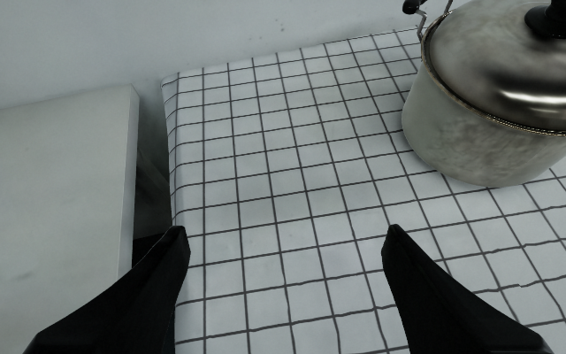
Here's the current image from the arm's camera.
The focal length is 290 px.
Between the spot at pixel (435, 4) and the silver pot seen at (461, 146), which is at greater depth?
The spot at pixel (435, 4)
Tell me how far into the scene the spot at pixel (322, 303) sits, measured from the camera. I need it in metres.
0.322 m
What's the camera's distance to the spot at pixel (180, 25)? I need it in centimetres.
47.0 cm
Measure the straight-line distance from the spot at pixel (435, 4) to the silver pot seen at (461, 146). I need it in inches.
14.3 in
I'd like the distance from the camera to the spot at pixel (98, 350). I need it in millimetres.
79 mm
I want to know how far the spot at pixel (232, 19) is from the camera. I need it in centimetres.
48.1 cm
